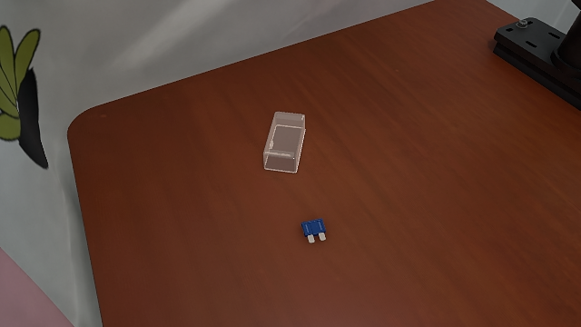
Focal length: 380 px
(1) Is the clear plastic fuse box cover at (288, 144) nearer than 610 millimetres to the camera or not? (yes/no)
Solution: yes
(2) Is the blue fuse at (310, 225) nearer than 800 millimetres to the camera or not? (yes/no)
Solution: yes
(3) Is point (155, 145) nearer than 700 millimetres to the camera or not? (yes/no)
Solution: yes
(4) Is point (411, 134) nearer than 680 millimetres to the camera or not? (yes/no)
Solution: yes
